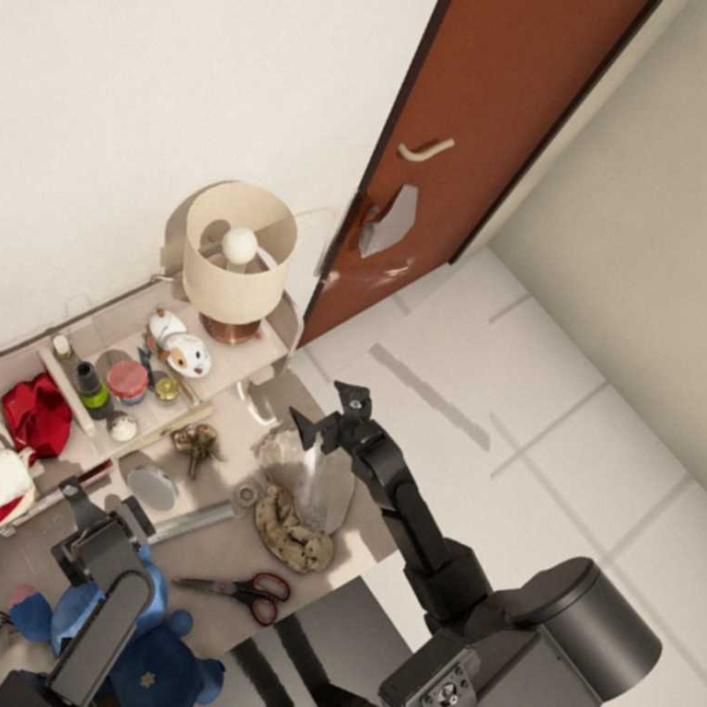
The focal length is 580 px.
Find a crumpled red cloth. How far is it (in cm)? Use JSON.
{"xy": [28, 408], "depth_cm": 95.7}
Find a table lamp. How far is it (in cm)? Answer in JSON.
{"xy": [259, 223], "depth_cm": 97.1}
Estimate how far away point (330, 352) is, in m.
2.133
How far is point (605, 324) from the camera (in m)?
2.170
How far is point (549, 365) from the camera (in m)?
2.271
